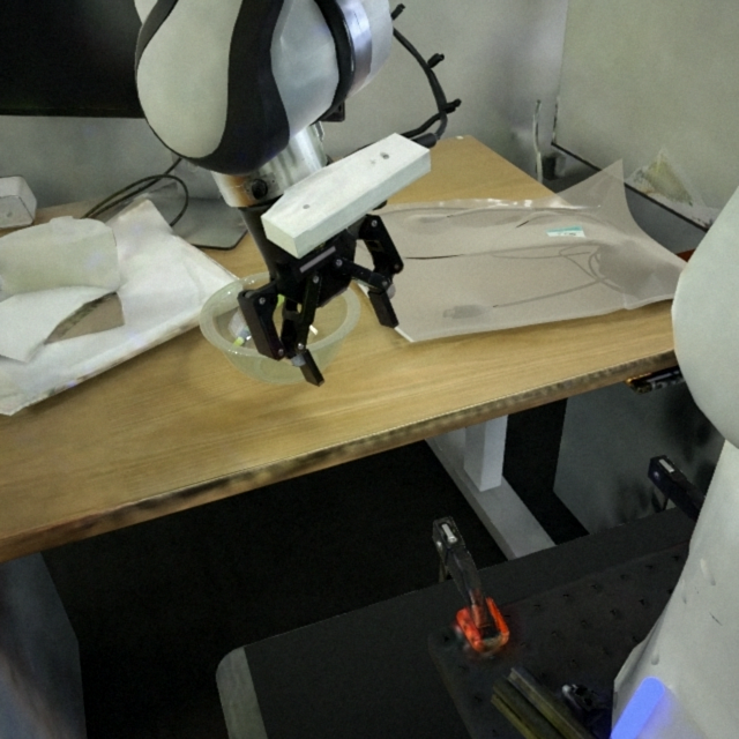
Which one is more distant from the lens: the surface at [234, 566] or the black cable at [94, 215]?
The surface at [234, 566]
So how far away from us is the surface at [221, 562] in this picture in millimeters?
1580 millimetres
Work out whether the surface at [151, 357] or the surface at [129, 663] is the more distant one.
The surface at [129, 663]
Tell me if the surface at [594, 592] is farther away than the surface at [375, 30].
Yes
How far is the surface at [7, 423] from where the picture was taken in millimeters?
841 millimetres
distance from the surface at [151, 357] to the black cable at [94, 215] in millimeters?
410 millimetres
